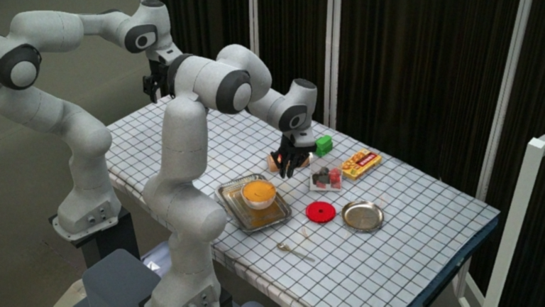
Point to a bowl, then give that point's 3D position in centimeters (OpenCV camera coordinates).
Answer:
(265, 204), at (-2.4, 16.5, 205.9)

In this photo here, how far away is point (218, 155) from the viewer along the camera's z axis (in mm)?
2341

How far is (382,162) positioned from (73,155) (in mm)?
1068

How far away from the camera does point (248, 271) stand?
6.279 ft

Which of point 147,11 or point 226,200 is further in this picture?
point 226,200

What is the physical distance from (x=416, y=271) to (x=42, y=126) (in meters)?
1.15

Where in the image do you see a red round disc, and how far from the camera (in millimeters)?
(325, 210), 2076 millimeters

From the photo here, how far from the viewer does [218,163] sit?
230.5cm

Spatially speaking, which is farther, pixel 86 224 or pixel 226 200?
pixel 226 200

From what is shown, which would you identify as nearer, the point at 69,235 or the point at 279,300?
the point at 279,300

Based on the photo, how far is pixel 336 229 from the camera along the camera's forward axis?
202.6 cm

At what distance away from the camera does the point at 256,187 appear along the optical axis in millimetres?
2124

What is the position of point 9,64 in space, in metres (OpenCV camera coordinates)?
(-0.643, -0.218, 1.552)

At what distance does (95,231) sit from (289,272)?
63.4 centimetres

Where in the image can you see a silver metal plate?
[359,209]

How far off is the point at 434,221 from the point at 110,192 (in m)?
1.04

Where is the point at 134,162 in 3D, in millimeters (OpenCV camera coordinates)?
(-505, 32, 2322)

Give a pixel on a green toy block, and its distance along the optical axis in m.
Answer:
(326, 146), 2.313 m

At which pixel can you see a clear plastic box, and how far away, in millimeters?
[324,173], 2128 millimeters

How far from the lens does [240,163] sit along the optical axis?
230.4 cm

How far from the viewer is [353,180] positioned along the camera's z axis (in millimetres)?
2213

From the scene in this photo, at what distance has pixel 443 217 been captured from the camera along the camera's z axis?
2.06m
